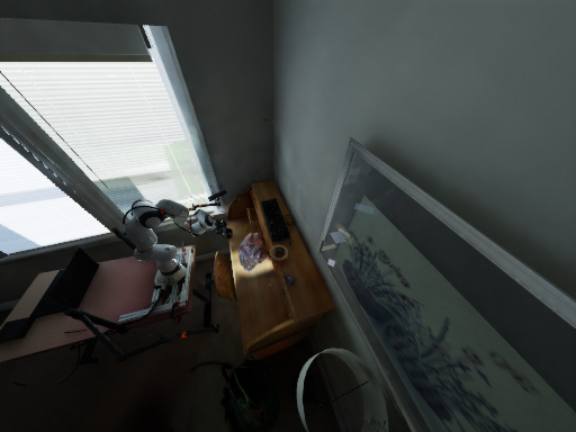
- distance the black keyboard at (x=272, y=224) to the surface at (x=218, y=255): 65.8 centimeters
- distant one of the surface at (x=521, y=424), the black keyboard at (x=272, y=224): the black keyboard at (x=272, y=224)
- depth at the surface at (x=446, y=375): 40.8 centimeters
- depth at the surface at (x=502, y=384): 30.6 centimeters
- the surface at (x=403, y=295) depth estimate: 47.9 centimeters
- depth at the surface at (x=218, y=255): 155.4 centimeters
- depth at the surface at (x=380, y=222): 49.7 centimeters
